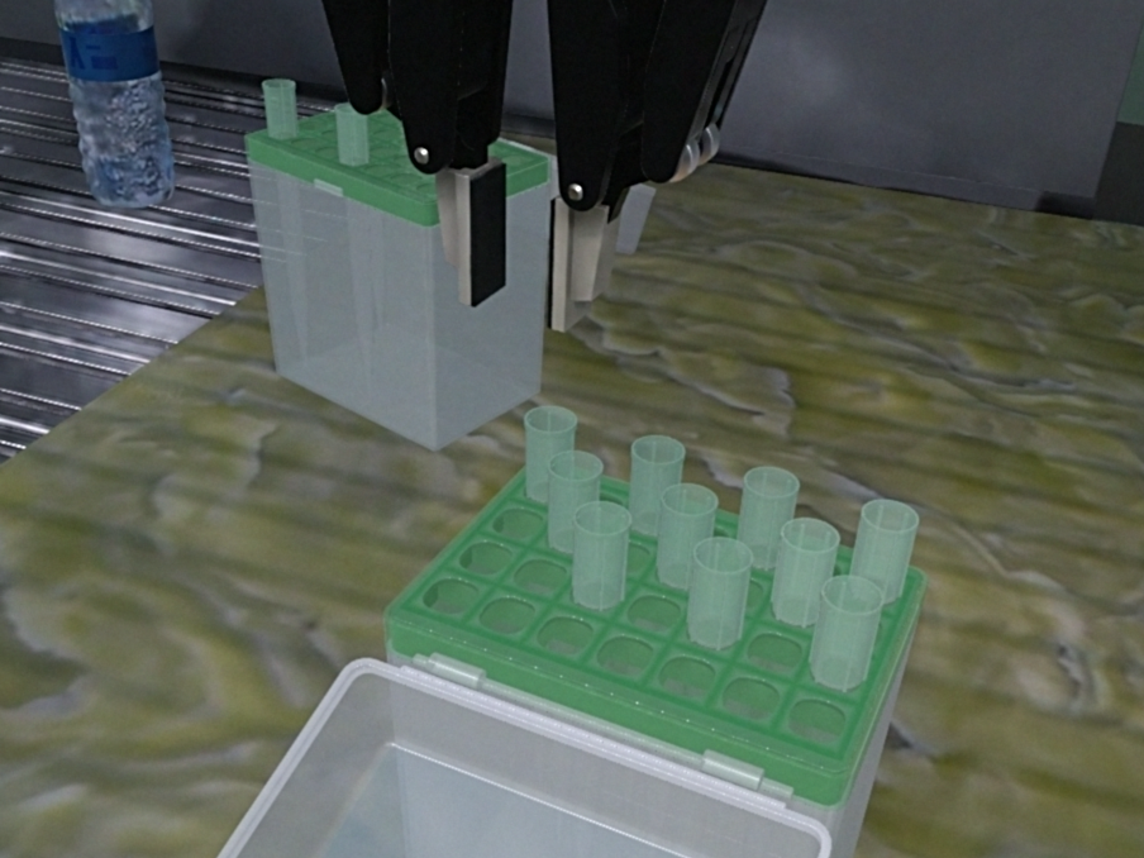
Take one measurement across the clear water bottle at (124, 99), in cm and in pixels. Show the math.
Real span ≈ 5.6 cm
Edges: (73, 107), (162, 94)
Span in pixels = √((162 − 73)² + (107 − 94)²) = 90 px
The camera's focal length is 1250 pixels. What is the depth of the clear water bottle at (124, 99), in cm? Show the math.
Depth = focal length × real span / span in pixels = 1250 × 5.6 / 90 = 77.8 cm
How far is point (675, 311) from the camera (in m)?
0.77
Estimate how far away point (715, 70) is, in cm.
27.6
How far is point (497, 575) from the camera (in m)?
0.33
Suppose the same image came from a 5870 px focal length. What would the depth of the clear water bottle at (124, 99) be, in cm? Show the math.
Depth = focal length × real span / span in pixels = 5870 × 5.6 / 90 = 365.2 cm
